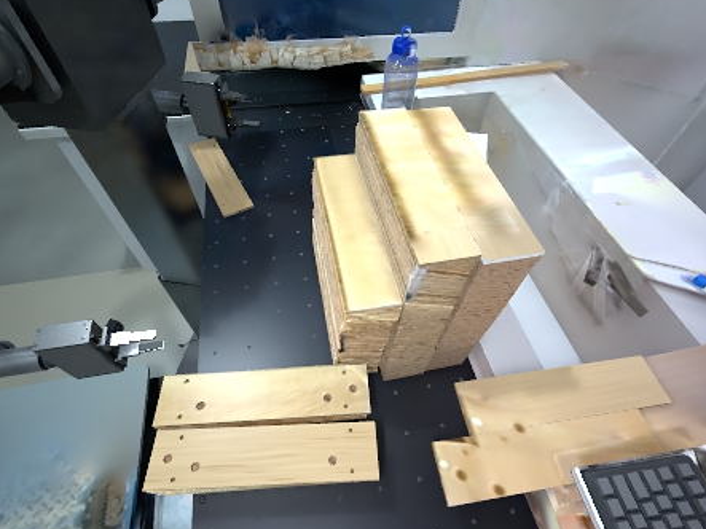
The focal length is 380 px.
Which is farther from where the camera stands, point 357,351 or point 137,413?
point 137,413

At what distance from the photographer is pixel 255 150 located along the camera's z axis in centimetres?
129.2

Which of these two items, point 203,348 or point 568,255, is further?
point 568,255

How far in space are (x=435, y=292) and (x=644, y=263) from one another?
0.659 meters

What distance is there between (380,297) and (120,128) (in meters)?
0.620

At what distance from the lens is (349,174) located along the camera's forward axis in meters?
0.771

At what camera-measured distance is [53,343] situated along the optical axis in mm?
622

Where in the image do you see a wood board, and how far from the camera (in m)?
[223,182], 1.177 m

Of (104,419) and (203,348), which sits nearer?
(203,348)

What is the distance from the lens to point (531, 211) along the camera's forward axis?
1253mm

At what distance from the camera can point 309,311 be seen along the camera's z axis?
3.011 feet

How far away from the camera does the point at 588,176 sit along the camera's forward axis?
1.096 meters

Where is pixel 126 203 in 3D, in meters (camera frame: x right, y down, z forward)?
(-0.554, -0.152, 0.924)

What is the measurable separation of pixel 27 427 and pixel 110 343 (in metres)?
1.227

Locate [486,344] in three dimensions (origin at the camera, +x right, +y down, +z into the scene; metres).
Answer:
(0.272, 0.162, 0.761)

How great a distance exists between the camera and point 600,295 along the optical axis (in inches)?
40.09

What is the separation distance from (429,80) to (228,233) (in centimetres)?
91.8

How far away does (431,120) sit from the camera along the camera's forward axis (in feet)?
2.367
